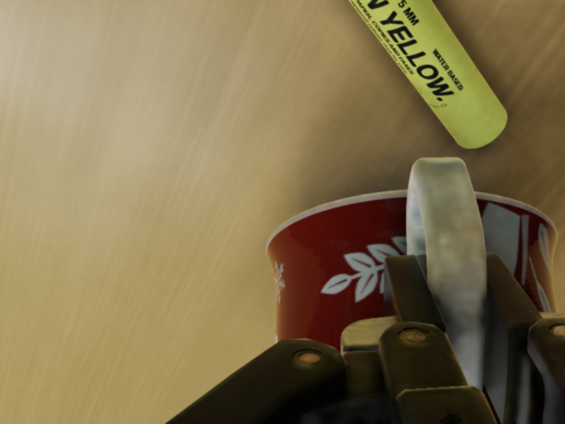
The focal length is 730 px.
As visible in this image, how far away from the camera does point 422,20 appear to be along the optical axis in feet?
0.62

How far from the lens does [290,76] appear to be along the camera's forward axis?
0.725 feet

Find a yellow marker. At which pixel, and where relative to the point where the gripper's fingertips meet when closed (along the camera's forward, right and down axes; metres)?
(421, 28), offset (0.023, 0.000, -0.067)

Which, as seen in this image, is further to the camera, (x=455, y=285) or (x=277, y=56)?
(x=277, y=56)

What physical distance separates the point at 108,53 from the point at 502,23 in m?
0.12

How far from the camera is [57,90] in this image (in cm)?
22.4

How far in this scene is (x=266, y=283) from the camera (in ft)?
0.94

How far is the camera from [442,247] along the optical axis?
0.479ft

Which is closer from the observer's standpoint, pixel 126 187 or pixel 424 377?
pixel 424 377

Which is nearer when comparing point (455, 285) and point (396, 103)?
point (455, 285)

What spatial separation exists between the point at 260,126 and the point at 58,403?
0.19m

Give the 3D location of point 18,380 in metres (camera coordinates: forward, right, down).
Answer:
(0.332, -0.120, 0.077)

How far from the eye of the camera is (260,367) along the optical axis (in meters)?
0.12

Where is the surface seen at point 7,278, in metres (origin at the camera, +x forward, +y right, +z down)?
(0.284, -0.107, 0.026)

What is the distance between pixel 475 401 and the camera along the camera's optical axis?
0.316 ft

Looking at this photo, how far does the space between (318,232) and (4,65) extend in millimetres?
106

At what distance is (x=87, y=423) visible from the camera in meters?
0.36

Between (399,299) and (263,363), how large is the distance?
3.9 centimetres
